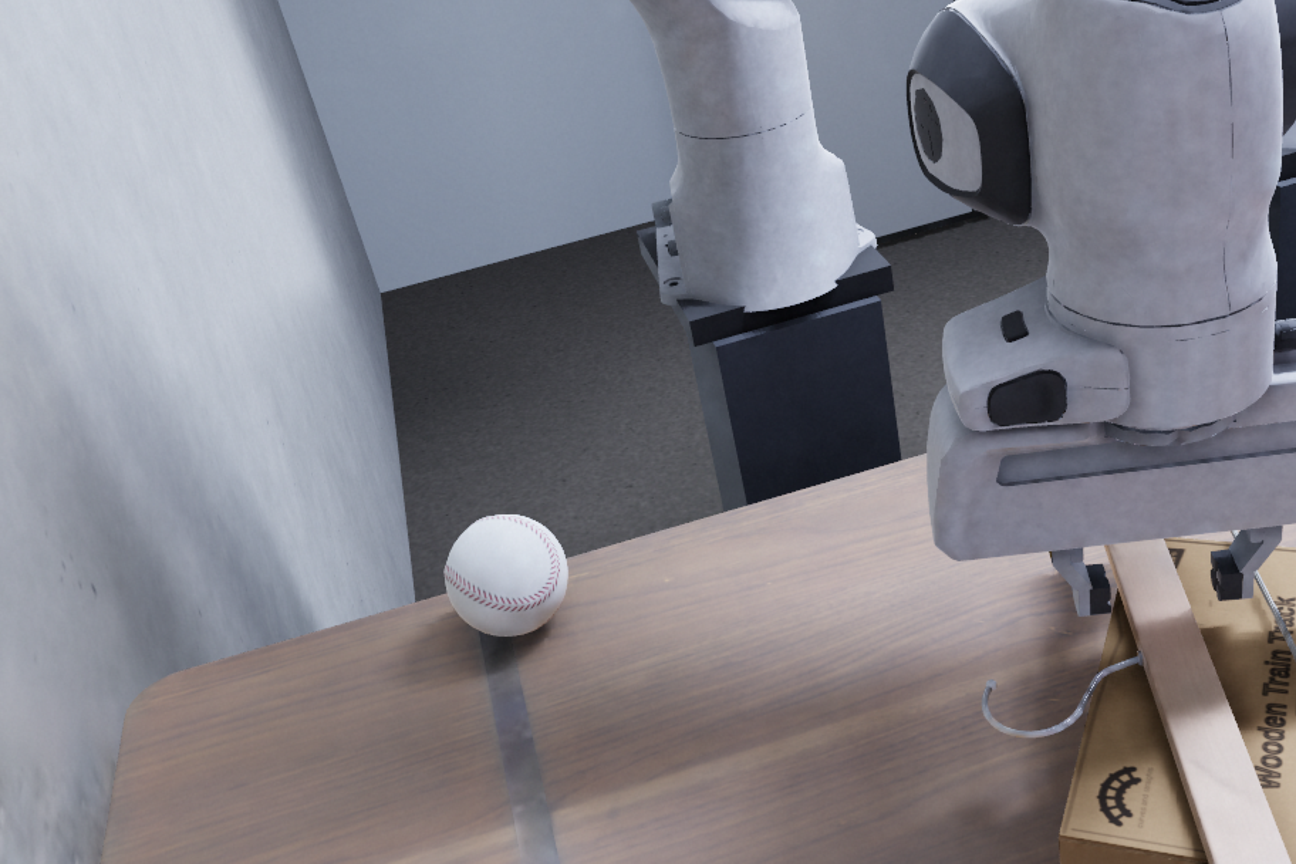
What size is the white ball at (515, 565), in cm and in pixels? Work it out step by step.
Real size ≈ 7.1 cm
Edges: (463, 618), (550, 531)
Size in the image = √((550 - 463)² + (618 - 531)²) = 123 px
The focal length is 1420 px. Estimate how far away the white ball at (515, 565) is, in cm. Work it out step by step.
Distance = focal length · real size / size in the image = 1420 · 7.1 / 123 = 82.0 cm
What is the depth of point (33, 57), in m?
1.080
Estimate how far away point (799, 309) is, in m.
1.140
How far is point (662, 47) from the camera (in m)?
1.056
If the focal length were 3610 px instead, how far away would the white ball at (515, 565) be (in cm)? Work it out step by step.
Distance = focal length · real size / size in the image = 3610 · 7.1 / 123 = 208.4 cm
